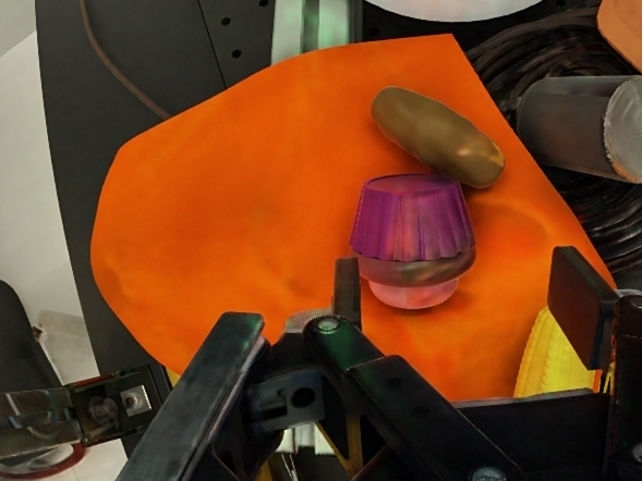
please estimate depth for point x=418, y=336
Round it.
0.21 metres
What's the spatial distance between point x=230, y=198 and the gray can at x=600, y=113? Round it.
0.15 metres
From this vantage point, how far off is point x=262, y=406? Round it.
0.12 metres
